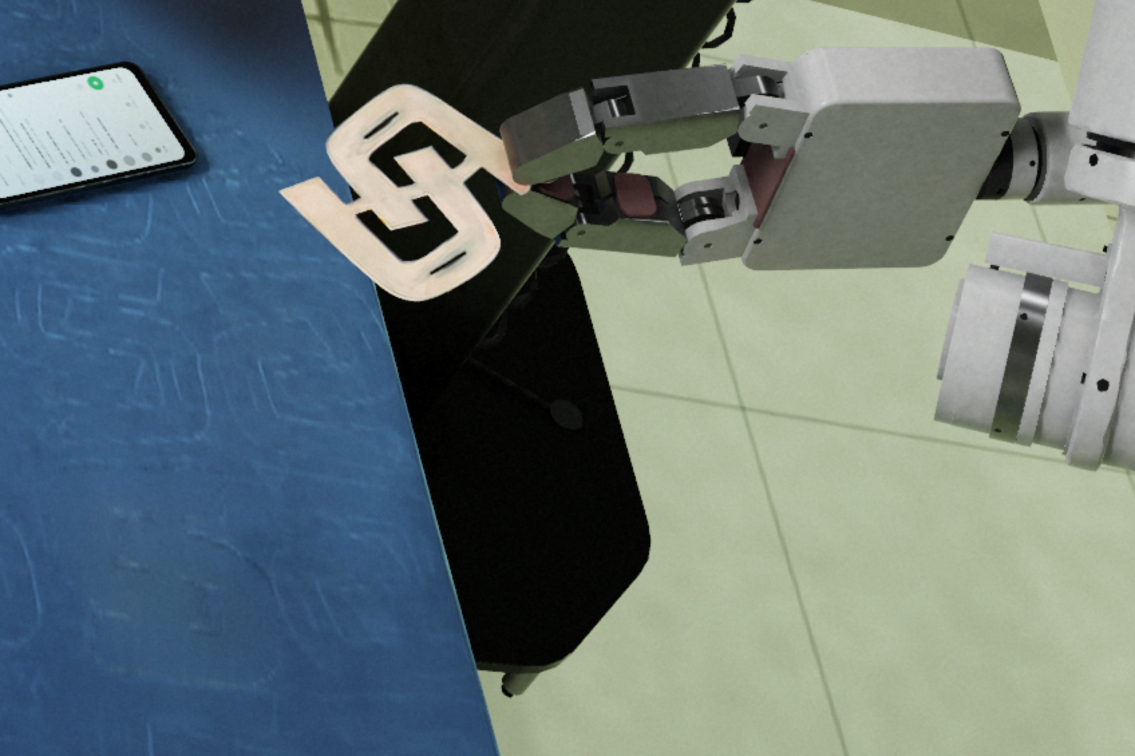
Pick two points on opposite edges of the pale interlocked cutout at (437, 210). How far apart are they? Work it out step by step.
Real size ≈ 11.5 cm
Endpoints: (339, 124), (493, 259)
Apparent size = √((493 - 339)² + (259 - 124)²) = 205 px
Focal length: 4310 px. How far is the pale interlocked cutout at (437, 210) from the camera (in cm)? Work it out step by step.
Depth = focal length · real size / apparent size = 4310 · 11.5 / 205 = 241.8 cm
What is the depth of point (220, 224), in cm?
246.1
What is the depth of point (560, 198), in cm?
236.5
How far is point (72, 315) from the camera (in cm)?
235.9
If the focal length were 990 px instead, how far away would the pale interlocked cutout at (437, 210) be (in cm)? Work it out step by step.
Depth = focal length · real size / apparent size = 990 · 11.5 / 205 = 55.5 cm
